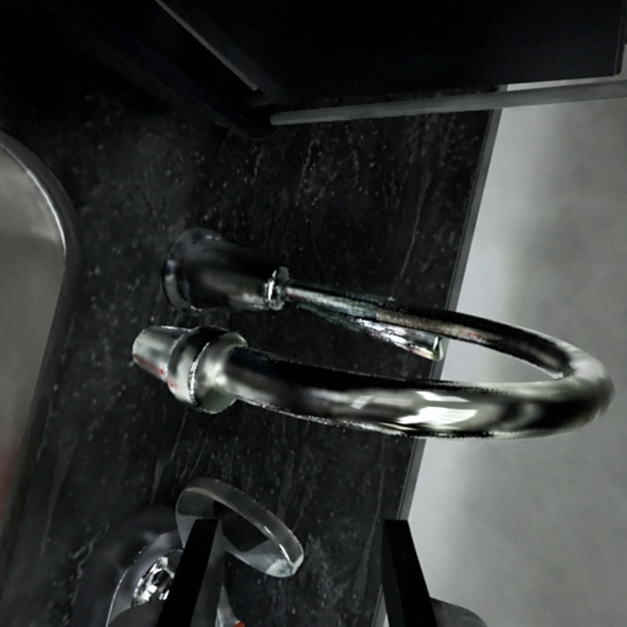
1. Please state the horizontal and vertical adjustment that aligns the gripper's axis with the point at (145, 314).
Left 70mm; up 51mm.
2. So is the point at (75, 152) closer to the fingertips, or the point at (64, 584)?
The point at (64, 584).
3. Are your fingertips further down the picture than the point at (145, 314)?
Yes.
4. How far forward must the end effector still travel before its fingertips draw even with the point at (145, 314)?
76mm.
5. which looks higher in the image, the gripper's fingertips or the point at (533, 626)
The gripper's fingertips.
